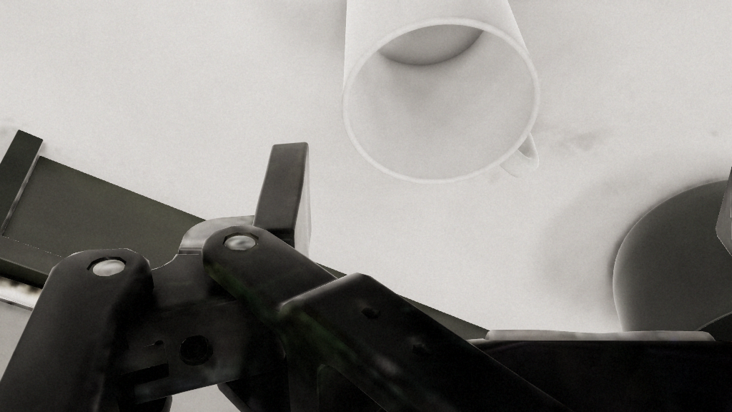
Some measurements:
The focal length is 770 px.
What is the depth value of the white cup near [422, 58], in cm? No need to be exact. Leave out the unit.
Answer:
34
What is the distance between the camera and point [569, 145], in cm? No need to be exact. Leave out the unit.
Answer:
38
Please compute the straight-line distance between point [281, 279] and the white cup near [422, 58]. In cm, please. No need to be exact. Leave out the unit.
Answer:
25
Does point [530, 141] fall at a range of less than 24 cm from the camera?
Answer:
nope
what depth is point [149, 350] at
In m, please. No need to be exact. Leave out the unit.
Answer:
0.11
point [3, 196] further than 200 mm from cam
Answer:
yep
